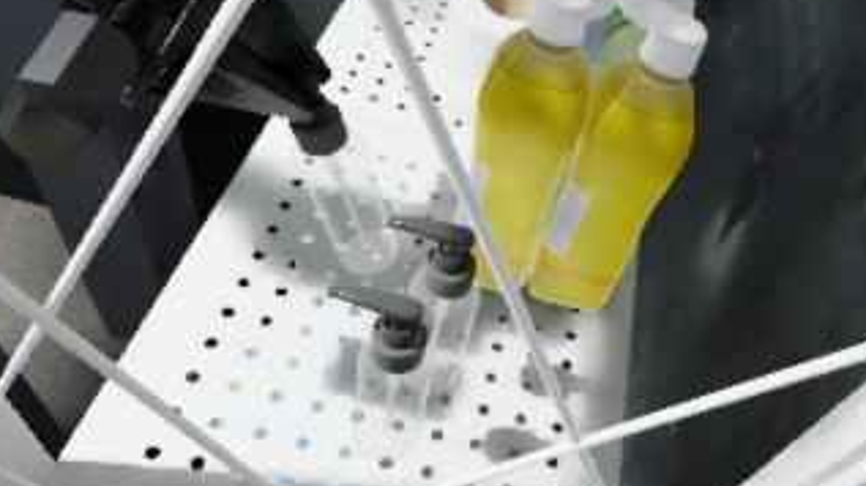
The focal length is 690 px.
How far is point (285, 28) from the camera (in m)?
0.326
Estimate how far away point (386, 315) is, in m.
0.311
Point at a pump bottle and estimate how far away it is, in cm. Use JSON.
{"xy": [337, 165], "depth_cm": 36.6}
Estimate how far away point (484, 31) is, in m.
0.546
